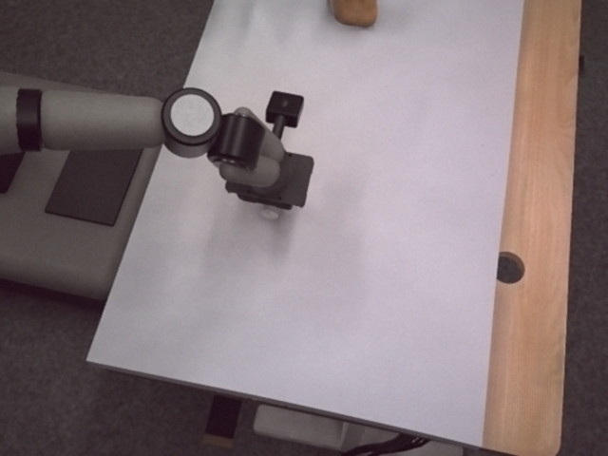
10 ft: is the spot at (237, 405) farther than that from the camera? Format: JSON
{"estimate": false}
If you measured straight from the spot at (237, 405) to the spot at (555, 408) with a ruler, what would you get (feet)? Format: JSON
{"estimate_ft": 2.5}
what depth is the spot at (580, 278) at
[feet] Format: JSON
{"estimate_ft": 5.4}
camera to the spot at (554, 266) longer than camera to the spot at (183, 71)? Format: JSON
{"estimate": false}
How much distance separates the camera from the spot at (469, 310) (feet)? Format: JSON
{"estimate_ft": 3.1}
Of the spot at (584, 297) and the spot at (555, 408), which sits deeper in the scene? Format: JSON
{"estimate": "spot at (584, 297)"}
What distance separates the spot at (554, 266) from the spot at (584, 297) (feet)? Format: JSON
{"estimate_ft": 2.2}
Now find how far the spot at (580, 278) is from the spot at (469, 310). [feet] Format: JSON
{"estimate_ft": 2.6}
